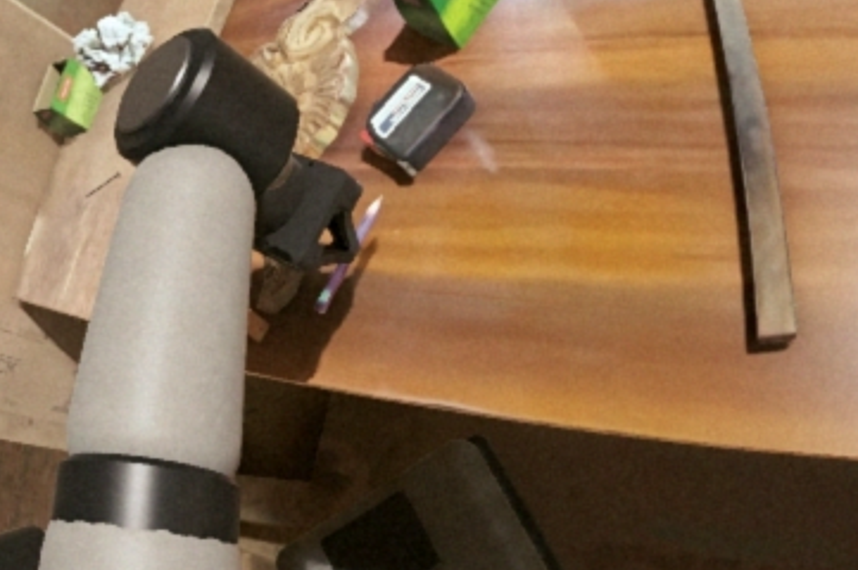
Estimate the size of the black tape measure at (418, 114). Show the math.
Real size ~ 8.6 cm
Opposite edges: (382, 154), (453, 76)
Size in the image = sqrt((453 - 382)**2 + (154 - 76)**2) = 105 px
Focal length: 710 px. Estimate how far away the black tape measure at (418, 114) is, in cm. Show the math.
Depth = focal length * real size / size in the image = 710 * 8.6 / 105 = 58.2 cm
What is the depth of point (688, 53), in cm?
50.3
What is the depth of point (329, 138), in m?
0.635
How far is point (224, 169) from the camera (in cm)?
25.8
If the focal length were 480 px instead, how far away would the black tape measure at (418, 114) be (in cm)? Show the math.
Depth = focal length * real size / size in the image = 480 * 8.6 / 105 = 39.3 cm
